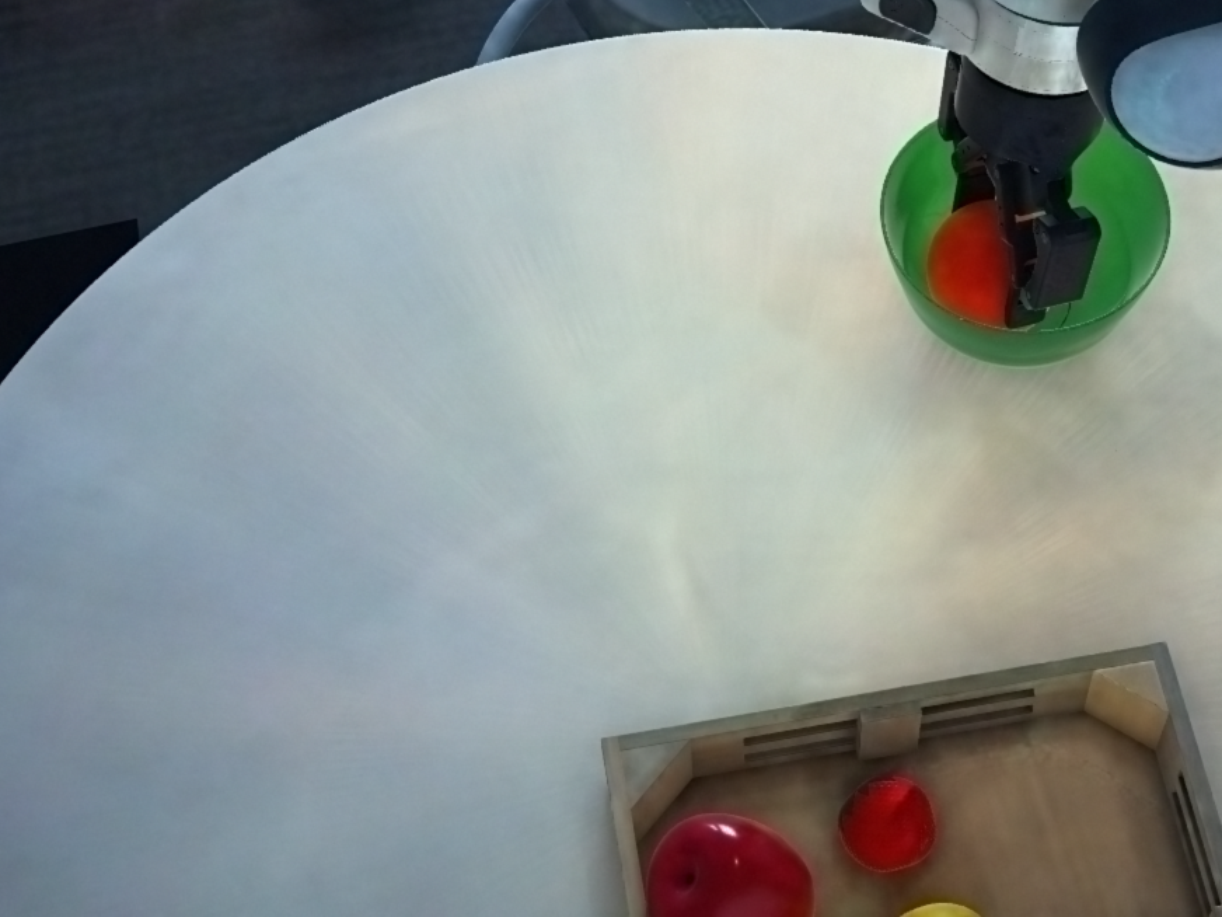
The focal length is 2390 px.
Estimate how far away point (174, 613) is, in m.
1.252
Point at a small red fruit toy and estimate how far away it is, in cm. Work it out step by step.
Position in the image: (883, 813)
Endpoints: (854, 790), (923, 859)
Size in pixels = sqrt((923 - 854)**2 + (859 - 790)**2) = 98 px
Actual size ~ 4.6 cm
Distance = focal length * actual size / size in pixels = 2390 * 4.6 / 98 = 112.2 cm
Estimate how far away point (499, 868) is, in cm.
117.5
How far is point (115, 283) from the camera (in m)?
1.361
